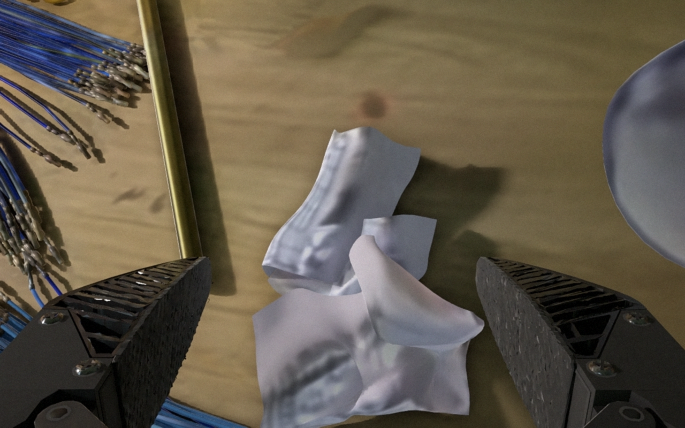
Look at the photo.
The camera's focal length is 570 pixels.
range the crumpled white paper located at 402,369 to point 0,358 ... 0.13 meters
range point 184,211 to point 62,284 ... 0.06 meters
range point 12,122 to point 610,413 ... 0.26 meters
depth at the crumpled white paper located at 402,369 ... 0.20 meters
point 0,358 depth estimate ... 0.12 meters
